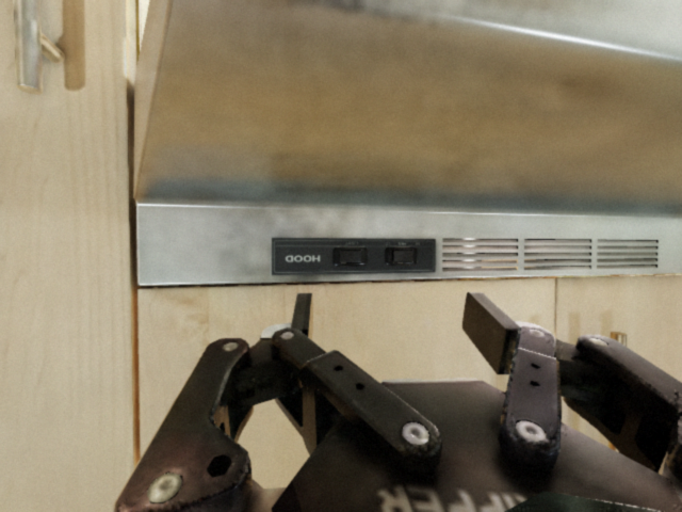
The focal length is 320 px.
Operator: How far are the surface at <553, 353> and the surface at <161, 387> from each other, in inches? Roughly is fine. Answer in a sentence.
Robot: A straight line from the surface at <553, 353> to the surface at <161, 387> would be 10 inches long.
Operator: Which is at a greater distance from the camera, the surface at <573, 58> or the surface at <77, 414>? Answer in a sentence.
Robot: Of the surface at <573, 58> and the surface at <77, 414>, the one farther from the camera is the surface at <77, 414>.
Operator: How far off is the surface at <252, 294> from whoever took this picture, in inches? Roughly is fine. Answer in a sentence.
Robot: Along the camera's viewing axis, the surface at <252, 294> is 10 inches out.
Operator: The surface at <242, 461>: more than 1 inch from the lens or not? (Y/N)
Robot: Y.
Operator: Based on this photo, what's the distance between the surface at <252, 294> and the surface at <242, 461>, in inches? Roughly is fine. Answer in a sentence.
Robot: The surface at <252, 294> and the surface at <242, 461> are 8 inches apart.
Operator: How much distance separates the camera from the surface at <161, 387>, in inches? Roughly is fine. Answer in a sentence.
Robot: Seen from the camera, the surface at <161, 387> lies at a depth of 10 inches.
